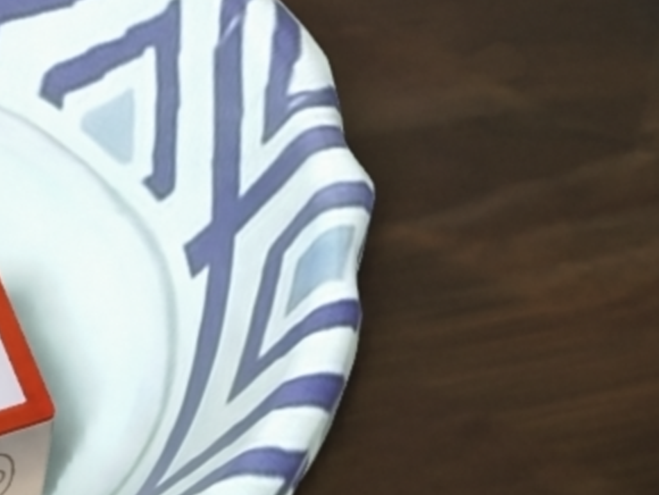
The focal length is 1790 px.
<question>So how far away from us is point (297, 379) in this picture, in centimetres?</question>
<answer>Around 25.0 cm.</answer>
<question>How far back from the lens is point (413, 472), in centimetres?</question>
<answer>Around 29.7 cm.</answer>
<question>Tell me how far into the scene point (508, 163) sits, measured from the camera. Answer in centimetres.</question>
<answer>Around 33.6 cm.</answer>
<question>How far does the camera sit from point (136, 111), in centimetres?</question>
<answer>Around 30.3 cm.</answer>
